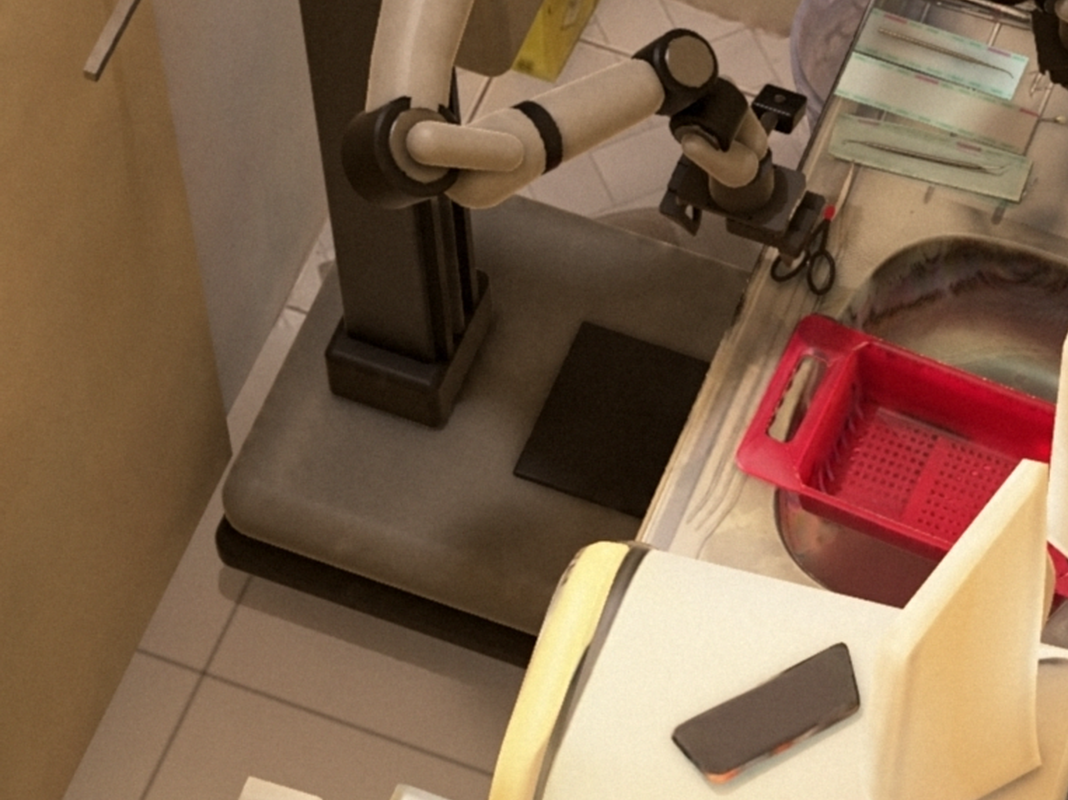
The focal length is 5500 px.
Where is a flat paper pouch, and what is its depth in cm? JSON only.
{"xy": [948, 115], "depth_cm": 509.3}
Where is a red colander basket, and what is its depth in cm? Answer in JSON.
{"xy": [908, 412], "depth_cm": 501.5}
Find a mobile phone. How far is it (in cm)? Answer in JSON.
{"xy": [719, 750], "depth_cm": 440.1}
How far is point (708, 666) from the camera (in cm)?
444.8
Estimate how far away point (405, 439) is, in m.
5.77
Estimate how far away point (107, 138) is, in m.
5.22
